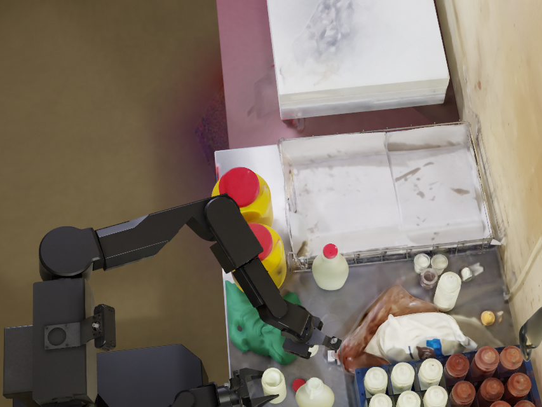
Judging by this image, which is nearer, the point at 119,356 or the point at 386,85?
the point at 386,85

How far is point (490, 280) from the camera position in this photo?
107.06 inches

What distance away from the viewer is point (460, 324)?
2.670 metres

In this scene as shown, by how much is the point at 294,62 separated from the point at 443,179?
571 millimetres

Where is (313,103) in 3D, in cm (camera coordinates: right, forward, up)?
(12.9, 300.5, 30.1)

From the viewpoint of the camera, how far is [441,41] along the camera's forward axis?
2998 mm

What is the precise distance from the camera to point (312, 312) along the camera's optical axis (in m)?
2.707

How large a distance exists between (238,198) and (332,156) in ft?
1.346

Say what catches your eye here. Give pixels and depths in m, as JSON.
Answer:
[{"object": "pale bottle", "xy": [277, 380], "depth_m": 2.474}, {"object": "paper-lined wire tray", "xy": [381, 179], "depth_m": 2.846}]

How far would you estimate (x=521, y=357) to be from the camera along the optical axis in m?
2.460

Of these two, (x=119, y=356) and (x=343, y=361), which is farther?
(x=119, y=356)

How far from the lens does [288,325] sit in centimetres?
233.7

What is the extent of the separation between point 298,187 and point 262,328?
44.1 cm

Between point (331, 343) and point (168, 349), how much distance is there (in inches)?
37.26

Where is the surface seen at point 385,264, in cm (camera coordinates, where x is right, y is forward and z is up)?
(31.8, 275.5, -17.0)

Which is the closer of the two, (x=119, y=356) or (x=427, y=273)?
(x=427, y=273)

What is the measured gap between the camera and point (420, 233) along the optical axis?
277.1 centimetres

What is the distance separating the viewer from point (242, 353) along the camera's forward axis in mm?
2668
